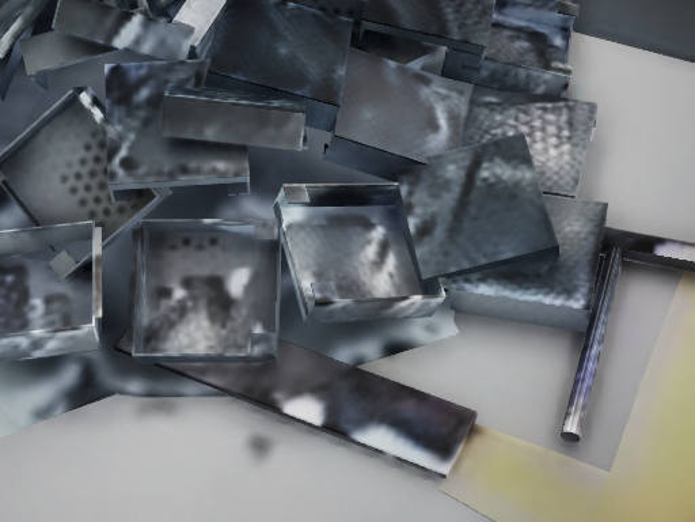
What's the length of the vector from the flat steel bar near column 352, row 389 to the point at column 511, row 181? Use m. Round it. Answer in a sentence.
My estimate is 0.08 meters.

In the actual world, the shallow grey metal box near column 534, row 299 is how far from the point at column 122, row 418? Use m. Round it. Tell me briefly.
Somewhere around 0.13 meters.

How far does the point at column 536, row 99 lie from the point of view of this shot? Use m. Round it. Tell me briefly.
Roughly 0.46 meters from the viewpoint.

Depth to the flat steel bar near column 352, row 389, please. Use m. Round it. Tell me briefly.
0.41 meters, roughly.

